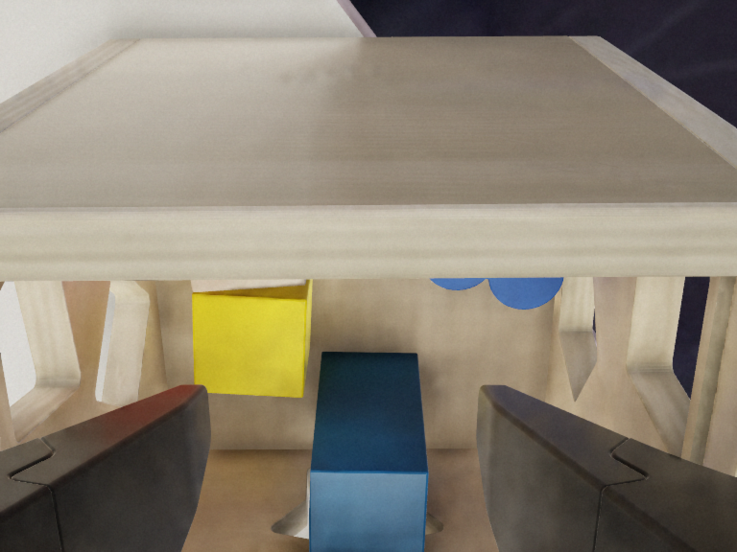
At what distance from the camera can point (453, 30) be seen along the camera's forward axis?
3.194 feet

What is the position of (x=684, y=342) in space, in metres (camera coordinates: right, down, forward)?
(0.410, 0.087, 1.134)

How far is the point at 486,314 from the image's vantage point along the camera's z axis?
265 mm

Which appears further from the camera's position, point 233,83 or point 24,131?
point 233,83

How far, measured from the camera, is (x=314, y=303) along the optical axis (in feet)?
0.864

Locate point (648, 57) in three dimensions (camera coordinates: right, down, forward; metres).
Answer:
(0.315, -0.247, 0.985)

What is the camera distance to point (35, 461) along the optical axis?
9.0 centimetres

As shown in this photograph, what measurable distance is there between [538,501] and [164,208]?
0.061 metres

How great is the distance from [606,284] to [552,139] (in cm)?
6.8

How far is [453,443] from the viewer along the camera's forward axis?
11.18 inches

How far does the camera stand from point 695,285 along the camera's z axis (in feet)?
3.612

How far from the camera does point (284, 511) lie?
0.257 metres

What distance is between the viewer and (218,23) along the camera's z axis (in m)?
0.243

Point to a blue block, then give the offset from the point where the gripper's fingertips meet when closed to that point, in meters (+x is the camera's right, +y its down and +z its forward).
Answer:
(361,392), offset (0.002, 0.013, 0.111)

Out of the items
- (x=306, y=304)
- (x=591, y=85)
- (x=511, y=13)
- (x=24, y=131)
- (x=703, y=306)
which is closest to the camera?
(x=24, y=131)

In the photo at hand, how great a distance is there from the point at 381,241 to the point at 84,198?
0.041m

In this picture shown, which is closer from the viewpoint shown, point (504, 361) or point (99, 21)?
point (99, 21)
